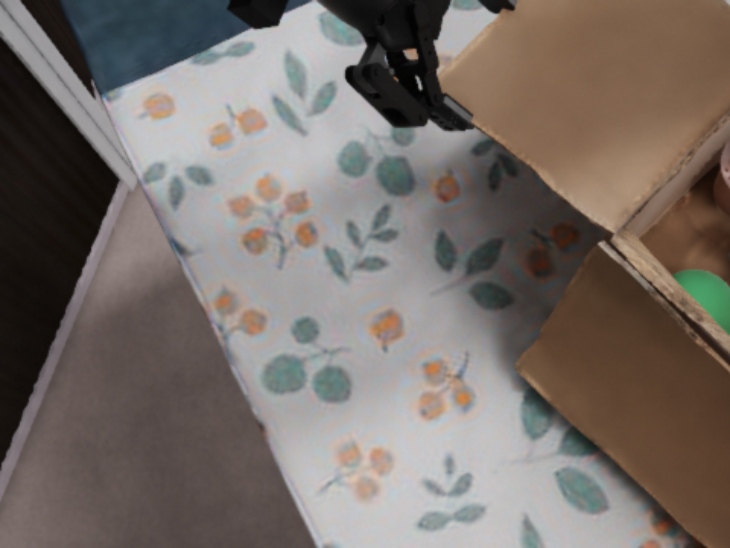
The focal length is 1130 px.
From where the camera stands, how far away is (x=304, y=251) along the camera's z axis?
0.92 meters

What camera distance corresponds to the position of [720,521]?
792 mm

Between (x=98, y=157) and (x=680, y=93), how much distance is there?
1039 millimetres

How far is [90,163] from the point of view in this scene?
1.59 meters

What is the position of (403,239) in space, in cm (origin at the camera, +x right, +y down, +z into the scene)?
(3.1, -2.8, 91.9)

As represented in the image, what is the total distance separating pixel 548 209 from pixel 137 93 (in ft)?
1.19

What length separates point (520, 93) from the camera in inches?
30.29

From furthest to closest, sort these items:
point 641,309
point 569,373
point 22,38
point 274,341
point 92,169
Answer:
point 92,169
point 22,38
point 274,341
point 569,373
point 641,309

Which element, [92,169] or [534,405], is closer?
[534,405]

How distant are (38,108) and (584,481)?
2.833 ft

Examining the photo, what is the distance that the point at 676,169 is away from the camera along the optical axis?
2.462 ft

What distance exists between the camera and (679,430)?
0.78 m

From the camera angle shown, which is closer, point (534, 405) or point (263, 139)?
point (534, 405)

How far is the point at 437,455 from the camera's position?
87.2 centimetres

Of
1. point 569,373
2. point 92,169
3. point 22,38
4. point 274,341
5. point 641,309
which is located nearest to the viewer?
point 641,309

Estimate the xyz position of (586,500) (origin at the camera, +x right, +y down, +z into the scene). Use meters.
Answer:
(0.167, 0.171, 0.856)

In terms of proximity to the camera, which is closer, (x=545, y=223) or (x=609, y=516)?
(x=609, y=516)

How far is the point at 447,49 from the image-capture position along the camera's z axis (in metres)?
0.96

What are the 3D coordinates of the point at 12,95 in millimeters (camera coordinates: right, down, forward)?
(-412, -209, 1326)

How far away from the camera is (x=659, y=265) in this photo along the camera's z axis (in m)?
0.73

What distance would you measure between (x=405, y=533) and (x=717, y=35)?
425 millimetres

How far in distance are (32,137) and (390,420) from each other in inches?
28.91

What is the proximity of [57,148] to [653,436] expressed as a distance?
3.130 feet
